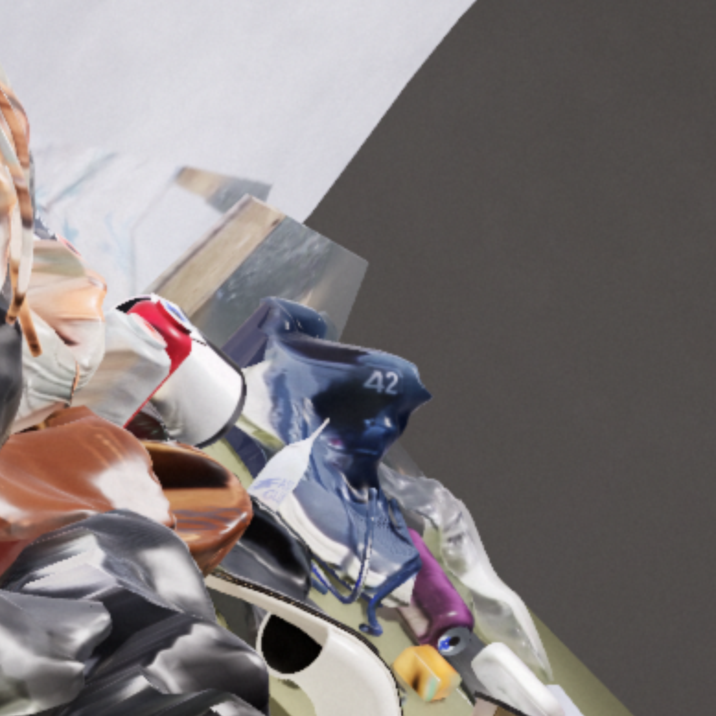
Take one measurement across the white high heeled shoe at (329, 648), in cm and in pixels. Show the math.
Physical size ≈ 4.9 cm
Opposite edges: (288, 679), (354, 631)
Apparent size = √((354 - 288)² + (679 - 631)²) = 82 px
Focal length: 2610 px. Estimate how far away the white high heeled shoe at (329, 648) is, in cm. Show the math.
Distance from the camera = focal length · physical size / apparent size = 2610 · 4.9 / 82 = 156.0 cm
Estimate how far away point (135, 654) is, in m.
1.162
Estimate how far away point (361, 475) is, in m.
2.085
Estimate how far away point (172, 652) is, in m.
1.170
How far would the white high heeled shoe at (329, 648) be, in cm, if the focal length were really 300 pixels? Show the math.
Distance from the camera = focal length · physical size / apparent size = 300 · 4.9 / 82 = 17.9 cm
